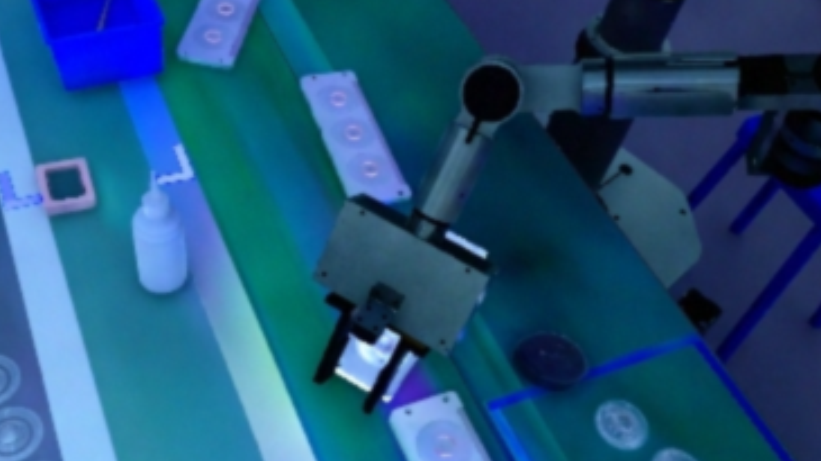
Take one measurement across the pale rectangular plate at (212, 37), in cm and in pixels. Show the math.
Actual size ≈ 7.7 cm
Edges: (198, 3), (249, 24)
Size in pixels = sqrt((249 - 198)^2 + (24 - 3)^2) = 55 px
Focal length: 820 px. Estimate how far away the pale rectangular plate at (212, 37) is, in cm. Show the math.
Distance = focal length * actual size / size in pixels = 820 * 7.7 / 55 = 114.8 cm
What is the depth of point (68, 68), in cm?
97.0
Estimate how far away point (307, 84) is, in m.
1.053
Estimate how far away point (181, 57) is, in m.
1.055
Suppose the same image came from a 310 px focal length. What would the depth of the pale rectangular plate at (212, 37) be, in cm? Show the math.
Distance = focal length * actual size / size in pixels = 310 * 7.7 / 55 = 43.4 cm
